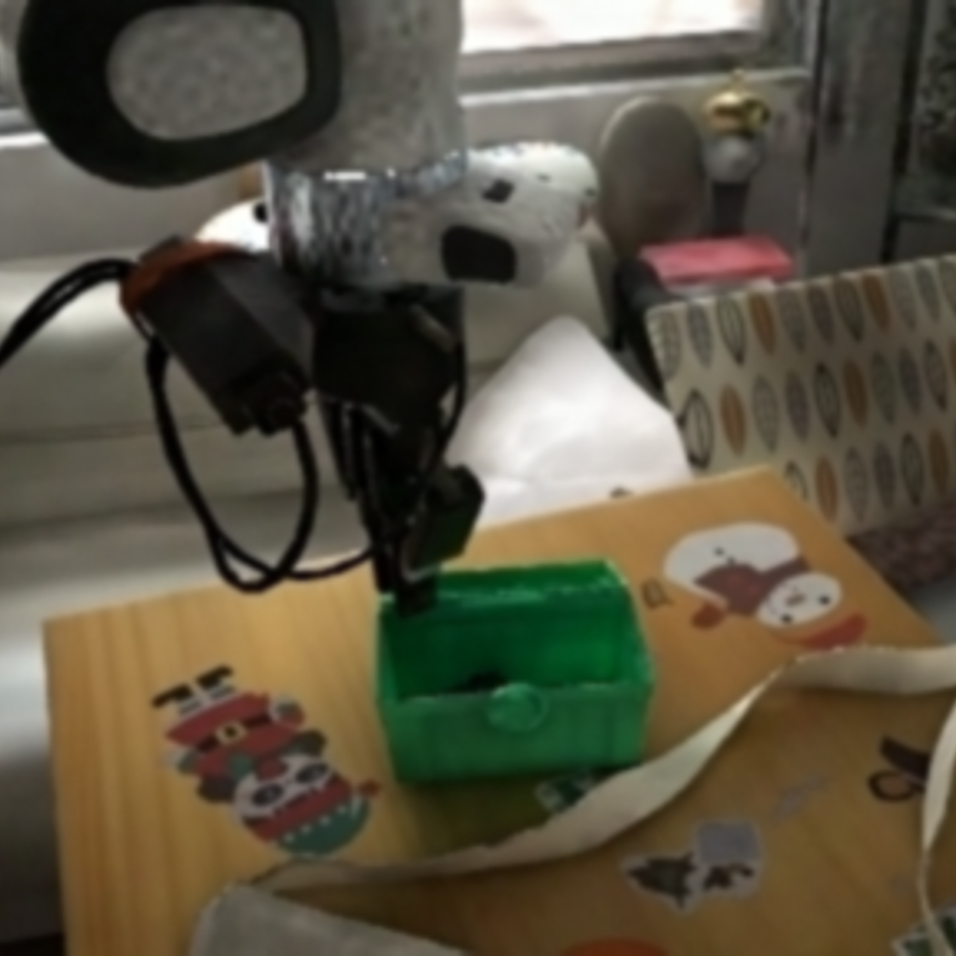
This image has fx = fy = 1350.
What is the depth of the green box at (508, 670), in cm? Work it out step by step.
True span ≈ 14.1 cm
Edge pixels: (375, 681), (646, 659)
Span in the image = √((646 − 375)² + (681 − 659)²) = 272 px
Depth = focal length × true span ÷ span in the image = 1350 × 14.1 ÷ 272 = 70.0 cm
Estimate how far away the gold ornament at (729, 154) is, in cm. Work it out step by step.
True span ≈ 11.2 cm
Edge pixels: (701, 154), (766, 154)
Span in the image = 766 − 701 = 65 px
Depth = focal length × true span ÷ span in the image = 1350 × 11.2 ÷ 65 = 232.6 cm
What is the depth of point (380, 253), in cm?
54.0
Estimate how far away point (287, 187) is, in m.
0.535
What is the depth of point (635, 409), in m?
1.851
